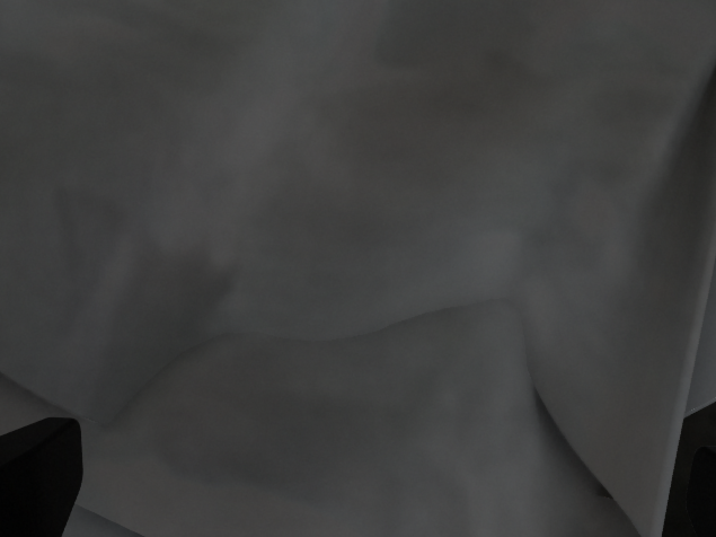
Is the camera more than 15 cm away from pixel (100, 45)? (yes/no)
yes
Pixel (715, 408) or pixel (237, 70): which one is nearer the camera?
pixel (237, 70)
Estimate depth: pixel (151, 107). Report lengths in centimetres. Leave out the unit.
22.1
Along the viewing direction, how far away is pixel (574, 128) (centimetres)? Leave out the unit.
21.8
